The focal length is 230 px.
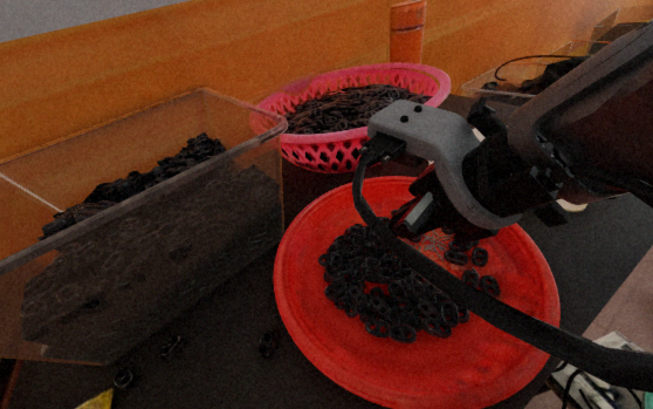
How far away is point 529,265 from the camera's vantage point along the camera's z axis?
20.1 cm

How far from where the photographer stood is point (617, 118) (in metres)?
0.09

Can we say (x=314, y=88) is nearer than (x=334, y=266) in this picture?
No

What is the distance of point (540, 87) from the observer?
2.333ft

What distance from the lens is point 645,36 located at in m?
0.09

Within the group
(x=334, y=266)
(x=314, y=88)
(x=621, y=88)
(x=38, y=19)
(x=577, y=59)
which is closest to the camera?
(x=621, y=88)

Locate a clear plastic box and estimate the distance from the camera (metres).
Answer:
(225,200), 0.207 metres

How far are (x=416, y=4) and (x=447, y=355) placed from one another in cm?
53.8

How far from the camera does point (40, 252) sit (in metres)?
0.13

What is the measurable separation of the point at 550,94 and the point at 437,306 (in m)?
0.16

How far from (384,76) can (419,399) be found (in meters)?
0.52

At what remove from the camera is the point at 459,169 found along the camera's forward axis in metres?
0.15

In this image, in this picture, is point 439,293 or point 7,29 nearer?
point 439,293

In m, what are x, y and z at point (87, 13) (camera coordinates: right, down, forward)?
(-0.307, -0.242, 0.286)

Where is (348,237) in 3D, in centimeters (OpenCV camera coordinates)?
(2.3, 3.9, 26.7)

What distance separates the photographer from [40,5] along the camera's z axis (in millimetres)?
262

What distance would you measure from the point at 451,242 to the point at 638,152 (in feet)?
0.55

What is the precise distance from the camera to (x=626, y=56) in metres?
0.09
